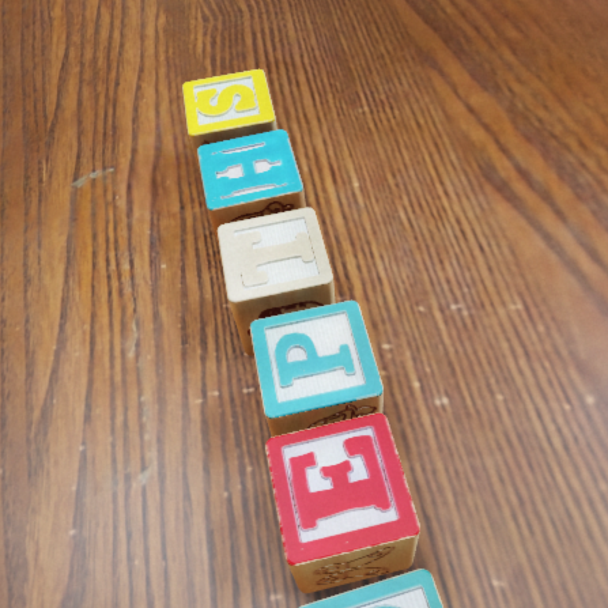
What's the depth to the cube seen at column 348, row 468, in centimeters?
14.6 centimetres or so.

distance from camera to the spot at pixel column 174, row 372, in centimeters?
Maybe 20.0 centimetres.

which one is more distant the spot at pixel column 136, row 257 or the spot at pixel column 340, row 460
The farther one is the spot at pixel column 136, row 257.

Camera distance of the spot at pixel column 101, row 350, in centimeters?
20.7 centimetres from the camera.

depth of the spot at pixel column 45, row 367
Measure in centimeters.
I'd say 20.5 centimetres.

